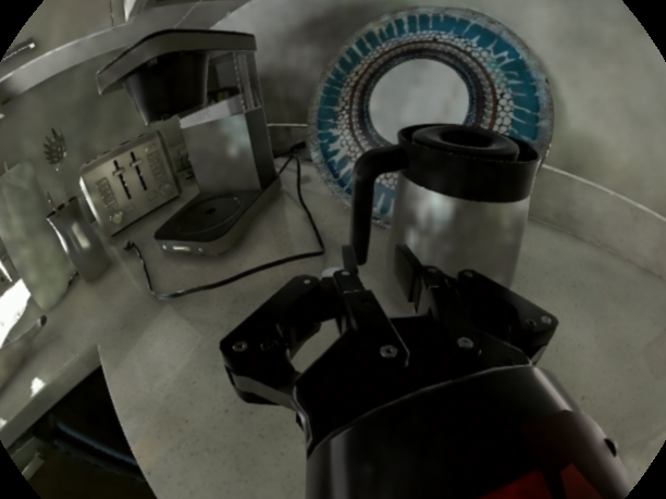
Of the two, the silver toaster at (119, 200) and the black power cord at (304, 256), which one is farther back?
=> The silver toaster
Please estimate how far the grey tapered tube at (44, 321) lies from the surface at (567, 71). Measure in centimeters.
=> 98.8cm
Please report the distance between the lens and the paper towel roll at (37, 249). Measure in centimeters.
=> 28.7cm
